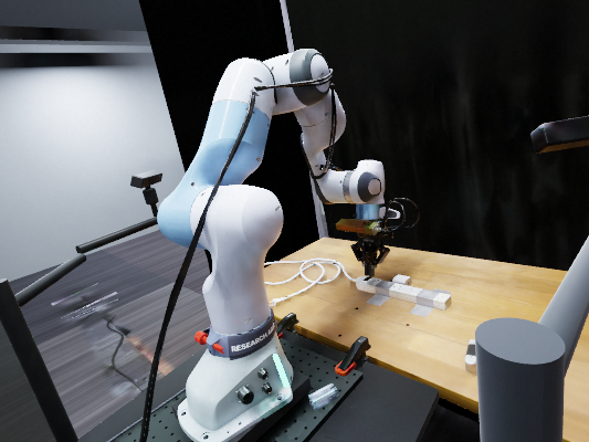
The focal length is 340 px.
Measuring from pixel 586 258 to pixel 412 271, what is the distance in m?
0.879

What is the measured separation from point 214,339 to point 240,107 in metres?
0.398

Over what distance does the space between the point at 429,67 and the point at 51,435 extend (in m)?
2.414

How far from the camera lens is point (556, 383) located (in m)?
0.136

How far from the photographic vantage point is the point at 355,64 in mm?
1296

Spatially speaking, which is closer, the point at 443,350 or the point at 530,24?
the point at 443,350

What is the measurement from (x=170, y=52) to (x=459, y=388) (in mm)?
1223

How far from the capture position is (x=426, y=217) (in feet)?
4.218

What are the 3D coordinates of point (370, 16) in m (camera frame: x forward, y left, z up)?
(1.199, -0.265, 0.715)

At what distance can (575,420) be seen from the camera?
0.555 m

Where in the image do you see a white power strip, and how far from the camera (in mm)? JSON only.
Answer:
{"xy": [395, 293], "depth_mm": 996}

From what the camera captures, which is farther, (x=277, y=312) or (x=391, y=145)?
(x=391, y=145)

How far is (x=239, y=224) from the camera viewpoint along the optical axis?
488 mm

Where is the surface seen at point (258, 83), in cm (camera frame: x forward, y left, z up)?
(59.6, 6.4, 23.9)

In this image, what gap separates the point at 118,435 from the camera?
2.136ft

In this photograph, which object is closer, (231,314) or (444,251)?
(231,314)

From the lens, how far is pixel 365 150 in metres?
1.383

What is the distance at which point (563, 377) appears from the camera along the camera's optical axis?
0.138 metres
